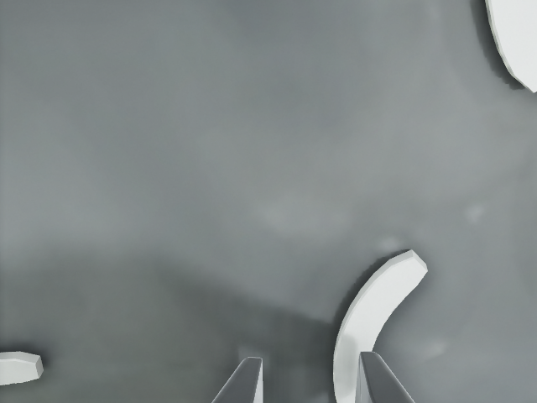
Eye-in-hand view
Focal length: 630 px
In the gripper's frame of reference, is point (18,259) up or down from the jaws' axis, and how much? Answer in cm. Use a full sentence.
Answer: The up/down move of the end effector in its own frame that lines it up with point (18,259) is 2 cm up.
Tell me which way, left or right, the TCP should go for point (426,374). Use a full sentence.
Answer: Compared with the jaws, point (426,374) is off to the right.
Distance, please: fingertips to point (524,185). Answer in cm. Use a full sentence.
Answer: The distance from the fingertips to point (524,185) is 5 cm.
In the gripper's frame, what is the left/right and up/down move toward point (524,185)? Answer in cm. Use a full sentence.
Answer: To line the gripper up with point (524,185) in its own frame, it should move 3 cm to the right and 4 cm up.
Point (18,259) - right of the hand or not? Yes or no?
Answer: no
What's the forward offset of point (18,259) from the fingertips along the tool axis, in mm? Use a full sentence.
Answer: The gripper's remaining advance to be level with point (18,259) is 8 mm.
